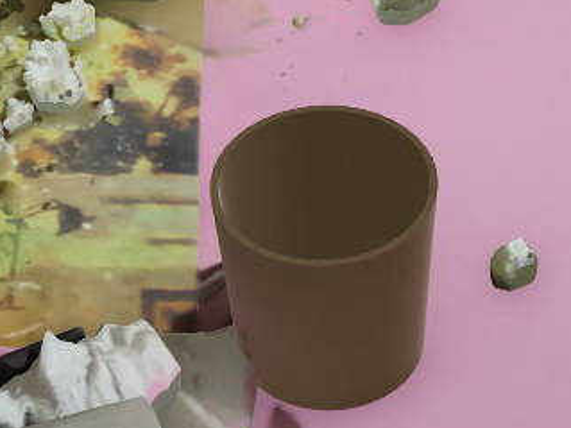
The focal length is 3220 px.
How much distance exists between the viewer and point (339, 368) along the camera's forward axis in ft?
3.93

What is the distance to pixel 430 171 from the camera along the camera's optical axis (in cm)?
118.5

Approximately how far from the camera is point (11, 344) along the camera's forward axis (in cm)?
124.6

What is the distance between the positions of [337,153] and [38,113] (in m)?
0.17

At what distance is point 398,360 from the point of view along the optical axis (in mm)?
1211

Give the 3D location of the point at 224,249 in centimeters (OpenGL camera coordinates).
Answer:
(-2.2, -1.3, -118.3)

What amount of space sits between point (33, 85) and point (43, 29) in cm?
4.3

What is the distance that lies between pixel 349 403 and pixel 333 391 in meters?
0.01

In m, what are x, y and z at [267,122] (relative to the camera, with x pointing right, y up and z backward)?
(-0.007, 0.034, -1.207)

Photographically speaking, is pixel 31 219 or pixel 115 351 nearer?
pixel 115 351

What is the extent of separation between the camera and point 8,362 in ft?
4.02

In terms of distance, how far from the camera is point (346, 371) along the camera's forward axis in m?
1.20

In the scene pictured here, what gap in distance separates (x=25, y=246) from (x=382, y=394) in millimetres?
163

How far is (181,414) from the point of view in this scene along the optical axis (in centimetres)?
120.6

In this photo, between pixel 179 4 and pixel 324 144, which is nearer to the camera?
pixel 324 144

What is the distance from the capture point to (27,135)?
132.8 centimetres

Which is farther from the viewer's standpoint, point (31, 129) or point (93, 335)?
point (31, 129)

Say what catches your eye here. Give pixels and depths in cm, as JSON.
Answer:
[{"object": "brown cup", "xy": [312, 328], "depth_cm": 118.1}]
